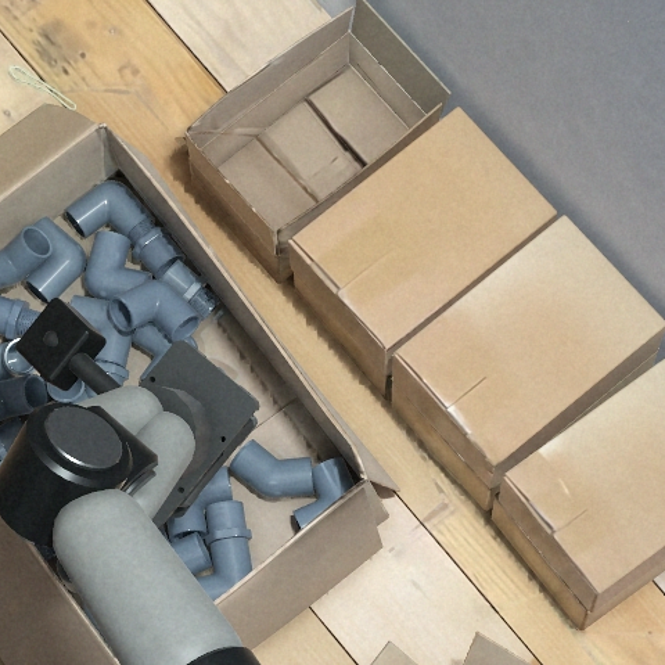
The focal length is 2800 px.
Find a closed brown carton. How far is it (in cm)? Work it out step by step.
Position in the image: (559, 313)
Edge pixels: (435, 426), (620, 273)
Size in the image = √((620 − 435)² + (426 − 273)²) = 240 px
Real size ≈ 15.9 cm
Depth = focal length × real size ÷ size in the image = 2800 × 15.9 ÷ 240 = 185.5 cm
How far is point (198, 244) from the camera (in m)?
1.892
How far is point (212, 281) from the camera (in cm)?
194.9
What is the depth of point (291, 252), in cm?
188.9
